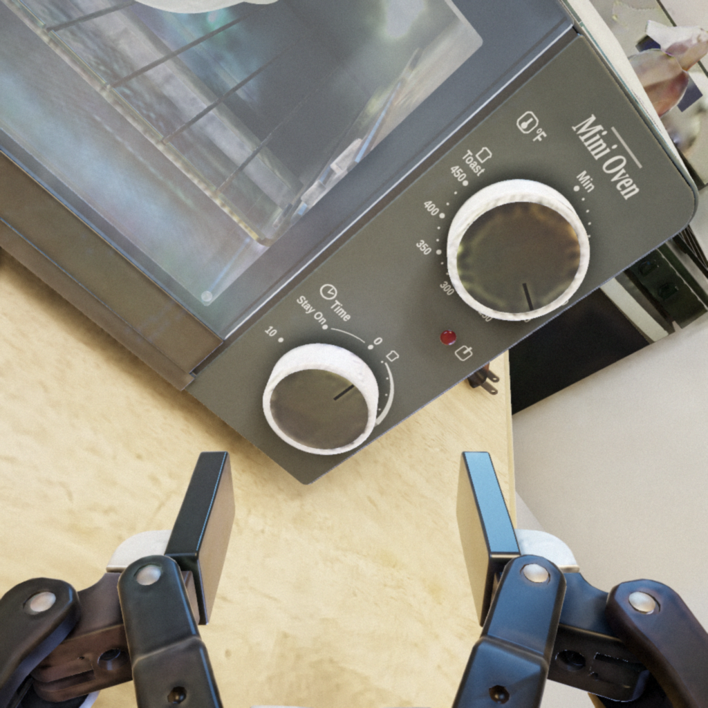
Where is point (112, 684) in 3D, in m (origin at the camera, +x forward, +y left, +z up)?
(0.124, 0.047, -0.064)

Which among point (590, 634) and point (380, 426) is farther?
point (380, 426)

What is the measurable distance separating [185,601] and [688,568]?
1529mm

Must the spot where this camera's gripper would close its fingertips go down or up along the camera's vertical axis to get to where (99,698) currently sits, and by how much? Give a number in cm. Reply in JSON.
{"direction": "down", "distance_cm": 7.8}

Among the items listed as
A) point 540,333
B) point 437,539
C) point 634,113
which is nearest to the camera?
point 634,113

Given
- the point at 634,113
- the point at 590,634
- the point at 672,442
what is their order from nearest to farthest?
the point at 590,634
the point at 634,113
the point at 672,442

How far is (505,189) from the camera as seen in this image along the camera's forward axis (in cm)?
18.8

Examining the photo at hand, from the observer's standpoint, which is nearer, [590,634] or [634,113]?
[590,634]

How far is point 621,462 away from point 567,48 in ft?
5.532

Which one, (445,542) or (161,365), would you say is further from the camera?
(445,542)

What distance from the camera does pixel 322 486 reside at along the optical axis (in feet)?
1.047

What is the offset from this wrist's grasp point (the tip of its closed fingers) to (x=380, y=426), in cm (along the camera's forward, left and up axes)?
(8.4, -1.3, 0.1)

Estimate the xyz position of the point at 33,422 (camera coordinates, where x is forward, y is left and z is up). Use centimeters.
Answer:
(23.0, 11.5, -2.5)

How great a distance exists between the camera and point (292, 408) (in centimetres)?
23.4

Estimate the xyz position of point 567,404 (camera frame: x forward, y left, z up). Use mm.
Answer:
(1983, -661, -157)

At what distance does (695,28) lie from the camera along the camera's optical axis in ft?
4.572

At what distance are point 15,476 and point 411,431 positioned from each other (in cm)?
23.6

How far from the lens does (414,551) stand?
0.345 meters

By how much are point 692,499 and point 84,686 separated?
1611mm

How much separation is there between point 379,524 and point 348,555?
3.2cm

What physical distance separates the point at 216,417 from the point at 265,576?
7.3 cm

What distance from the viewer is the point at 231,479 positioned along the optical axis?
0.166m

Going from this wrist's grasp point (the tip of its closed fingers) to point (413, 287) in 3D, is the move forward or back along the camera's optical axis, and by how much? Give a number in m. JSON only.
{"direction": "forward", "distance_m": 0.051}

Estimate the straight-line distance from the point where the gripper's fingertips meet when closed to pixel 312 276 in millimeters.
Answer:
79

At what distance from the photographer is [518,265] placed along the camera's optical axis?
0.643ft

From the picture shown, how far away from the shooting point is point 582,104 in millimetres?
186

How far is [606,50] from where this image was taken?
0.210 metres
